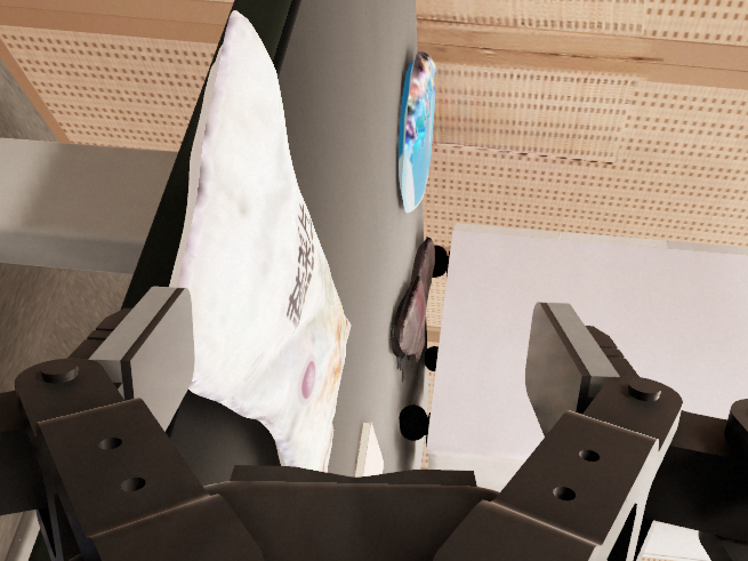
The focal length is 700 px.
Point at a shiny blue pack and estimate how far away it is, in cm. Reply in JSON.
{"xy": [410, 131], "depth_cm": 67.2}
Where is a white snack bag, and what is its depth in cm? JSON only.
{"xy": [271, 243], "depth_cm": 21.5}
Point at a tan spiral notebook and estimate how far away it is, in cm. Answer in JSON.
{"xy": [374, 461], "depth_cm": 66.5}
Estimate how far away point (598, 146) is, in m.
1.140
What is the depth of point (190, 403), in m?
0.230
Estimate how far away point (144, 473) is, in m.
0.076
